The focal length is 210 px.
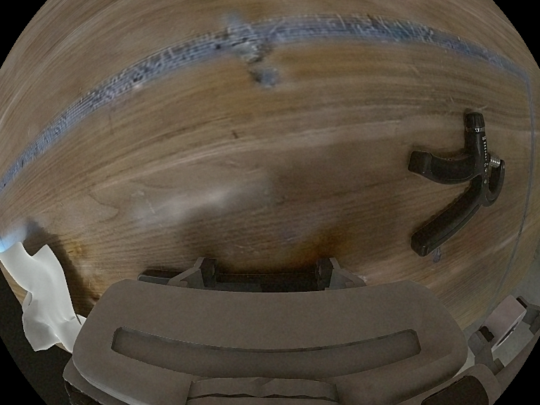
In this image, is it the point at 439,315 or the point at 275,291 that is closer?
the point at 439,315

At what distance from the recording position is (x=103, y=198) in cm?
14.1

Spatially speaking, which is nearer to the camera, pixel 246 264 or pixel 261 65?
pixel 261 65

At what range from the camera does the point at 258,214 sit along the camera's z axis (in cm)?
14.7

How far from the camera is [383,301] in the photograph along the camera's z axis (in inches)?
3.57

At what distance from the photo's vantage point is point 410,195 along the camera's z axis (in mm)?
144

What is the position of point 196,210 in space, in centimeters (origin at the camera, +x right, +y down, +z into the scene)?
(-5.4, 0.6, 14.6)

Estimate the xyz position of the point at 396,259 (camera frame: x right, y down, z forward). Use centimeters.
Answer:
(11.7, 5.3, 16.3)

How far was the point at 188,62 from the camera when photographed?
0.369ft

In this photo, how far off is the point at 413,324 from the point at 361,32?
187mm

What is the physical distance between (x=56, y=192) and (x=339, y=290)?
27.6 cm

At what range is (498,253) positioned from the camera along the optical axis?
17.6 cm

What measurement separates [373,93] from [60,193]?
302 millimetres

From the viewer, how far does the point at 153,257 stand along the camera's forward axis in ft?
0.52

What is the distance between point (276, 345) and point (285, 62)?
0.517ft

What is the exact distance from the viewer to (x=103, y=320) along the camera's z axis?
0.07 m

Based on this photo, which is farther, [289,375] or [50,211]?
[50,211]
